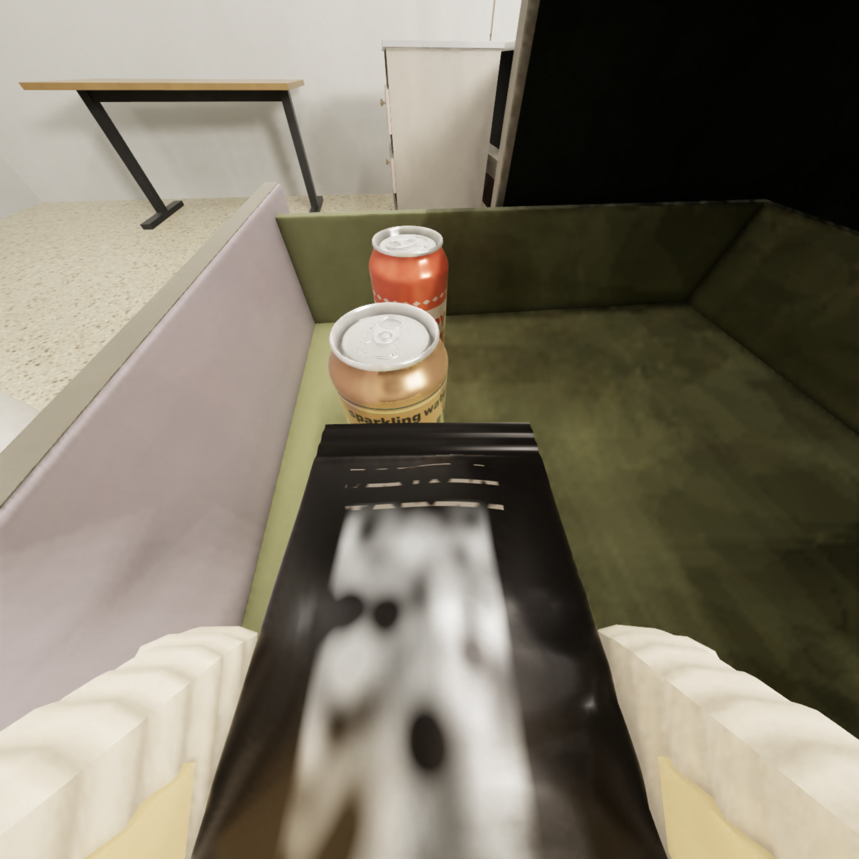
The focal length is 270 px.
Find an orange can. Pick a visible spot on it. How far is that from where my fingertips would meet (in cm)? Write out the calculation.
Where the fingertips would meet: pixel (428, 651), depth ≈ 5.5 cm
Orange can: pixel (392, 386), depth ≈ 12.3 cm
Forward = object depth - fingertip depth = 12.3 - 5.5 = 6.8 cm
Right of the fingertips ≈ -1.7 cm
Down from the fingertips ≈ -6.6 cm
Total distance = √(forward² + right² + down²) = √(6.8² + (-1.7)² + (-6.6)²) = 9.6 cm
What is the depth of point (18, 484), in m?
0.07
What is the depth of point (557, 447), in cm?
23.0
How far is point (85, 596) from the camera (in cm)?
8.6
